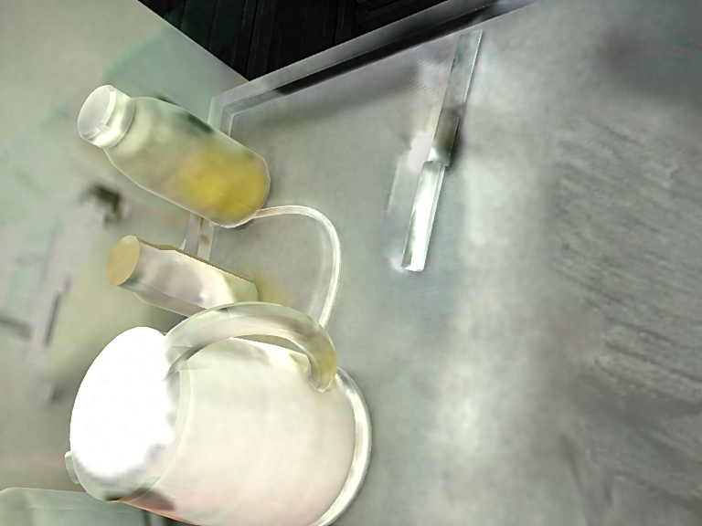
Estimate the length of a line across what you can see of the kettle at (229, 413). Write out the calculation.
Physical span ≈ 22.8 cm
Opposite edges: (72, 413), (354, 413)
Span in the image = 354 - 72 = 282 px
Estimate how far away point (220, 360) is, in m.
0.517
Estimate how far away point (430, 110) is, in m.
0.697
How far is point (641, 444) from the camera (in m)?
0.476
